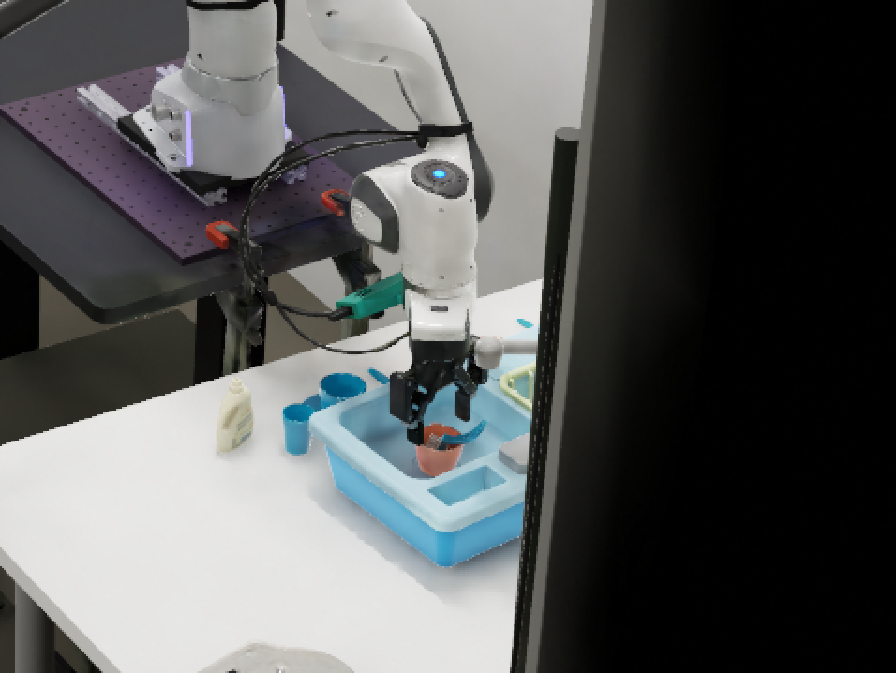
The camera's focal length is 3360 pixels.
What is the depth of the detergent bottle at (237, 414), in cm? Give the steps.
True size ≈ 8.7 cm
Endpoints: (231, 451), (242, 384)
Apparent size = √((242 - 231)² + (451 - 384)²) = 68 px
Distance from the camera = focal length · true size / apparent size = 3360 · 8.7 / 68 = 429.9 cm
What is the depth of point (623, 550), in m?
2.758
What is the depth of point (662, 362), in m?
2.633
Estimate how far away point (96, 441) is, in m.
4.107
